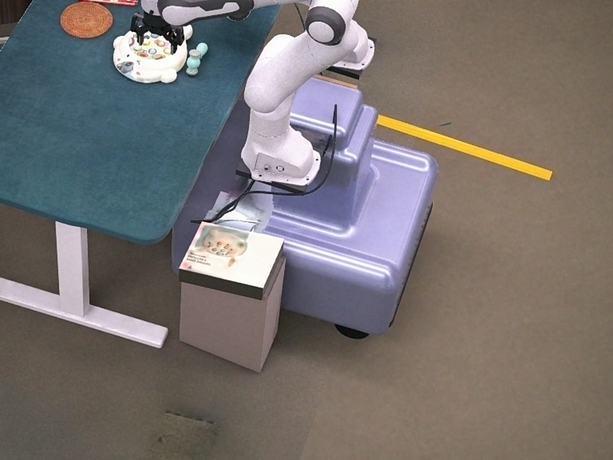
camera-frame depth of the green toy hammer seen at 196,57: 468 cm
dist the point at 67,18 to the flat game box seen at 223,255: 87 cm
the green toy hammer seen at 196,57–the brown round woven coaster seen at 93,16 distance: 39 cm
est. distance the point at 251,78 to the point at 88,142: 59 cm
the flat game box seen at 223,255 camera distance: 467 cm
